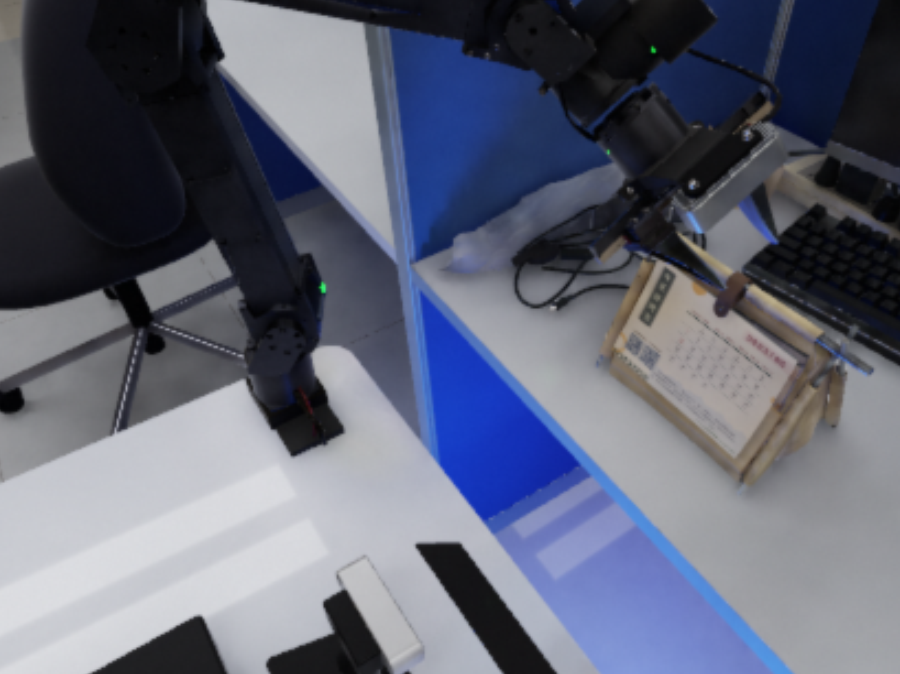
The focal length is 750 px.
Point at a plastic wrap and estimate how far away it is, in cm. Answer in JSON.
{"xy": [595, 190], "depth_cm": 94.7}
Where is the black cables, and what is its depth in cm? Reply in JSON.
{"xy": [544, 249], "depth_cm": 88.8}
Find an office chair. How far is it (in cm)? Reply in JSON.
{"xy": [111, 208], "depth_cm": 118.2}
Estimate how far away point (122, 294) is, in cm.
162.5
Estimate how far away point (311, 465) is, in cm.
70.3
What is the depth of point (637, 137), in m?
0.529
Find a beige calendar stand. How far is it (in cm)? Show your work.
Pixel: (758, 390)
Edge pixels: (640, 268), (816, 425)
Apparent span = sqrt((816 - 640)**2 + (425 - 268)**2) = 236 px
Physical span ~ 20.9 cm
Depth = focal length * physical span / apparent span = 750 * 20.9 / 236 = 66.4 cm
